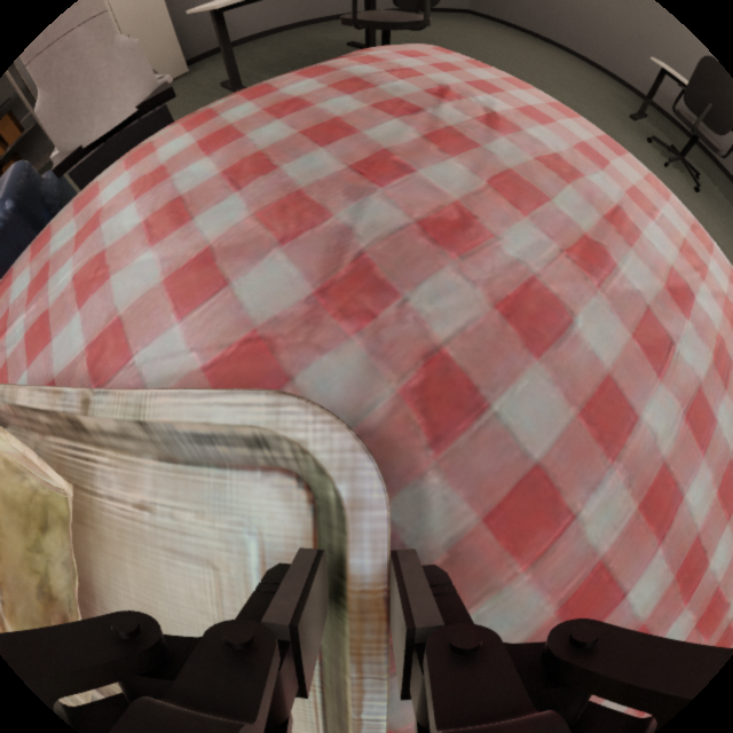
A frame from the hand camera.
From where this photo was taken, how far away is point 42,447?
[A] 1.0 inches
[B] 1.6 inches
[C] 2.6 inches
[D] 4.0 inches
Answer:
D
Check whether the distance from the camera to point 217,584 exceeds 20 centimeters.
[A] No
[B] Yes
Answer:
A
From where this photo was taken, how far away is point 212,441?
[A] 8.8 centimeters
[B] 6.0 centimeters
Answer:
A
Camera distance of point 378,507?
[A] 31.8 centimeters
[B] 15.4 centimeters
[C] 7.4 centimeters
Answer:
C
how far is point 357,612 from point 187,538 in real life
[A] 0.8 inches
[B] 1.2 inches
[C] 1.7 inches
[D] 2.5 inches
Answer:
D
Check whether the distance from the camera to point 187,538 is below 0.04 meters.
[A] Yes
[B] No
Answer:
B
